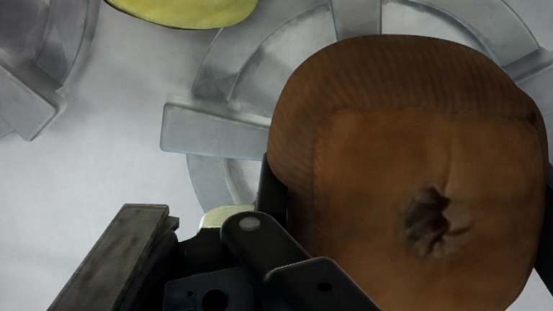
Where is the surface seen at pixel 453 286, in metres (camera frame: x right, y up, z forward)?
(0.041, -0.031, 0.141)

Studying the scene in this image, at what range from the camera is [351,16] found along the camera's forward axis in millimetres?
182

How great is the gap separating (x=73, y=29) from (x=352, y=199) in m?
0.121

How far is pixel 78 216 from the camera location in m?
0.243

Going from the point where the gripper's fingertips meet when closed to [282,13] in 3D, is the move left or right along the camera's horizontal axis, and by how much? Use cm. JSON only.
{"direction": "left", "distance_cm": 3.1}

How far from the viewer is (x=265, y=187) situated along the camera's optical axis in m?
0.141

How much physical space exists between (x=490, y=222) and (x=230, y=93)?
0.352 ft

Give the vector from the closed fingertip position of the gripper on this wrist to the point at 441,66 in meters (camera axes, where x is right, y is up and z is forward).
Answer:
(0.005, 0.026, -0.031)

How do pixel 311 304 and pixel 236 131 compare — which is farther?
pixel 236 131

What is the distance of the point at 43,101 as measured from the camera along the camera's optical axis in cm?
19.7

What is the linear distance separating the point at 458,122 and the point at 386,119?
1.7 centimetres

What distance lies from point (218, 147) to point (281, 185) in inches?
2.47

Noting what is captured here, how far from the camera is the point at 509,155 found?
0.137 metres

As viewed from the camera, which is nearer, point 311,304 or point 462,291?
point 311,304

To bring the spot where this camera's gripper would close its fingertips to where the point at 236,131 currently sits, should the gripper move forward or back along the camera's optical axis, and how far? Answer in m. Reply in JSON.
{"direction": "forward", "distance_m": 0.027}

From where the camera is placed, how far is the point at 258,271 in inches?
4.22

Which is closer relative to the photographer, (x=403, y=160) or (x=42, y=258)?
(x=403, y=160)

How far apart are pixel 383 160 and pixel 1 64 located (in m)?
0.131

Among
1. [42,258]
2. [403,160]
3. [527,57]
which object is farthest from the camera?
[42,258]

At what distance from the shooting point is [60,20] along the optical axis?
0.201 meters

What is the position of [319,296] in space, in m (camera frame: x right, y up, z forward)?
(0.007, -0.022, 0.093)

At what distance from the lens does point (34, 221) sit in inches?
9.63

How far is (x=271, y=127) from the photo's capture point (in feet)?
0.509

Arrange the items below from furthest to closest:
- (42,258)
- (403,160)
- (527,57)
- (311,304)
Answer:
(42,258) > (527,57) > (403,160) > (311,304)

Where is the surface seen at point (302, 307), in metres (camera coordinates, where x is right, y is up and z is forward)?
(0.004, -0.023, 0.092)

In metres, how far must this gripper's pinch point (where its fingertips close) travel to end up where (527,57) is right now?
0.065
